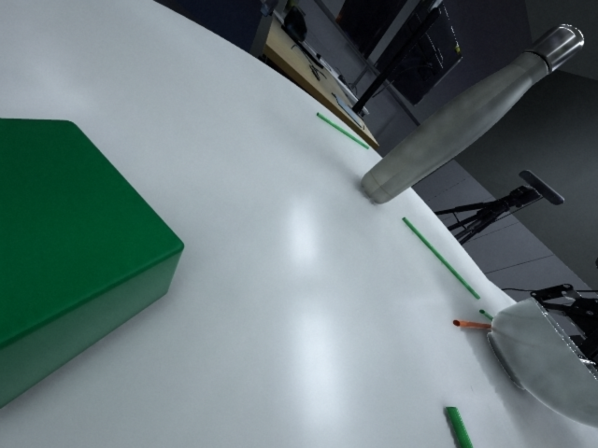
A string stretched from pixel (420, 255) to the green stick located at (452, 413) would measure 23 centimetres.
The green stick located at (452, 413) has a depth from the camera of 14 centimetres.
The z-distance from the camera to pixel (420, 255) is 32 centimetres.
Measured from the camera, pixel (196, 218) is 11 centimetres away.
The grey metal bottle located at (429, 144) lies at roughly 24 centimetres from the camera.
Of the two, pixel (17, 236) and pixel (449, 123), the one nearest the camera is pixel (17, 236).
